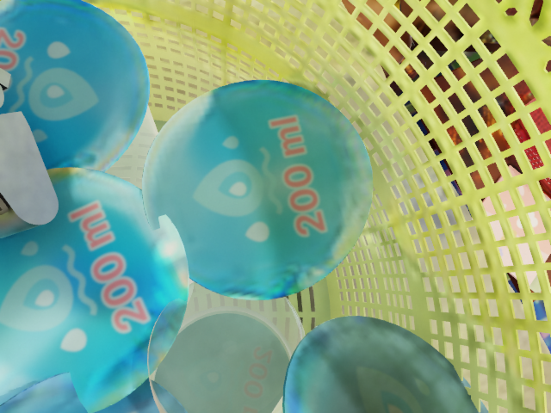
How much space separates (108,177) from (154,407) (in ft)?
0.231

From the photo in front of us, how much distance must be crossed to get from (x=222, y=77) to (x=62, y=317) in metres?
0.118

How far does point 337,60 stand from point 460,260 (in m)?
0.078

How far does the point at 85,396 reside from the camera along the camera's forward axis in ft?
0.327

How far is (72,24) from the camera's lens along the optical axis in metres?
0.120

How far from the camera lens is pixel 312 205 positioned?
11.3cm

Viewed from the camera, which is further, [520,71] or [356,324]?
[356,324]

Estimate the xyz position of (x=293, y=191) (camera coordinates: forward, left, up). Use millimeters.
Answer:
(113, -6, 5)

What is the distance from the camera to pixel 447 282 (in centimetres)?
11.8

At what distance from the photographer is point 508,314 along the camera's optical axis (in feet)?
0.332

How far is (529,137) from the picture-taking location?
2.066ft

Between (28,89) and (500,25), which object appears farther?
(28,89)

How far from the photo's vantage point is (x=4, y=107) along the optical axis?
11.4cm

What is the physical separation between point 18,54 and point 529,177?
15.8 centimetres

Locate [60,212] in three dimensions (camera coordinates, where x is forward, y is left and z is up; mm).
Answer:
(108, 65, -2)

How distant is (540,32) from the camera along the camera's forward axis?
0.080 m
